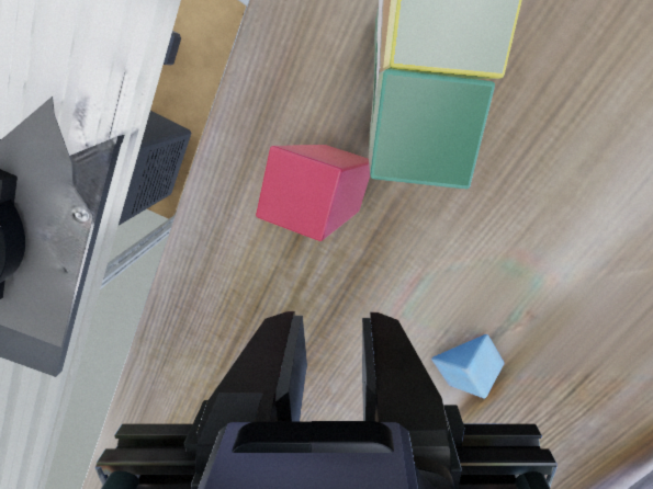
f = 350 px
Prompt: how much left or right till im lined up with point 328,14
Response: 0.2 in to the left.

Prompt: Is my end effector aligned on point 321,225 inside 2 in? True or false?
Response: True.

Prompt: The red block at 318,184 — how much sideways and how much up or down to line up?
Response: 0.2 in to the left, then 1.9 in up.

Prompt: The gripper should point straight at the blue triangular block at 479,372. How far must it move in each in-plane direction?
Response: 3.4 in to the right, then 3.5 in down.

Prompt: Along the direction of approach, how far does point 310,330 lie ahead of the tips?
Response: 3.6 in.

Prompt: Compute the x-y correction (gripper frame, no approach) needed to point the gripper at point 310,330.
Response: 0.9 in to the left, then 2.8 in down.

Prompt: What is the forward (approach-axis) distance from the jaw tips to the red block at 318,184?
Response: 1.0 in.

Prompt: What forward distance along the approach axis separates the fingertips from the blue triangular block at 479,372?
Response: 2.8 in.

